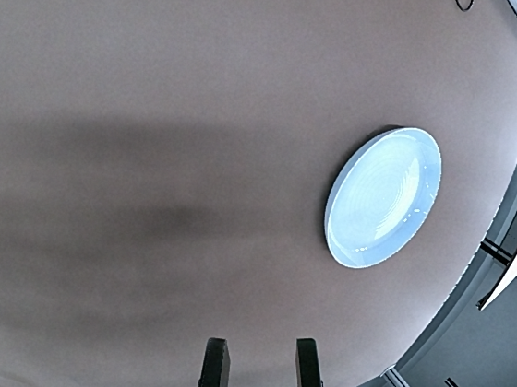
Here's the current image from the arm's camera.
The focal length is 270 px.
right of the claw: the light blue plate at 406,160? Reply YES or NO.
YES

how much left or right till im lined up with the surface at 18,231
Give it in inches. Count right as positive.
-9.3

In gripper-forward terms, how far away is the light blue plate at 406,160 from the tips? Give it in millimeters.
221

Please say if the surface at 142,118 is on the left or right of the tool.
left

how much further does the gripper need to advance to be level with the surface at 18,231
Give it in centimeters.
6.5

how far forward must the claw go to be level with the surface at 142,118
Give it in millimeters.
113

